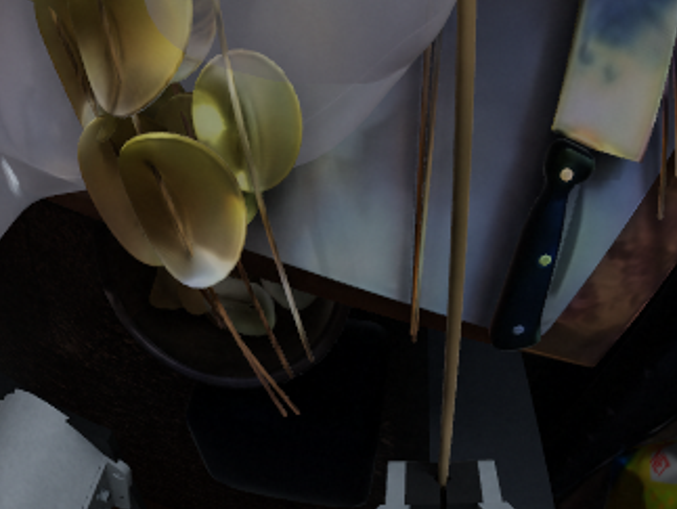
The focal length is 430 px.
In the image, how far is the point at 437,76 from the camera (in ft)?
0.487

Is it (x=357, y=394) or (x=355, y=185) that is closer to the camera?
(x=355, y=185)

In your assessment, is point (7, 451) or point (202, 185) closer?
point (202, 185)

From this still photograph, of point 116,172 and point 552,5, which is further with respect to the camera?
point 116,172

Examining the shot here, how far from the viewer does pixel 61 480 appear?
0.314 m

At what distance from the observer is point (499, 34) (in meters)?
0.137

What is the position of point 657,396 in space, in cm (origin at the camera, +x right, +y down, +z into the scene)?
(34.2, 16.4, 36.3)

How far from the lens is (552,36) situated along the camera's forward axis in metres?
0.132

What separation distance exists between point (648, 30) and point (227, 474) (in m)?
0.850

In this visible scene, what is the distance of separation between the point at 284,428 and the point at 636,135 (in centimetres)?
59.9

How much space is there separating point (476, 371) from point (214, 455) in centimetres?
48.1

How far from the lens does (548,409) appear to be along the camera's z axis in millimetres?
610

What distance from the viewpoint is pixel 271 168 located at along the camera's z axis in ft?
0.549

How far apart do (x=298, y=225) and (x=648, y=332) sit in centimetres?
40.4

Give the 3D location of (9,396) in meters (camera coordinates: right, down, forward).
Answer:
(-0.347, 0.144, 0.343)

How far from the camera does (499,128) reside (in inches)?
6.16

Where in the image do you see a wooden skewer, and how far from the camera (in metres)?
(466, 118), 0.057 metres

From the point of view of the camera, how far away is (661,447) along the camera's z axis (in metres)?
0.357
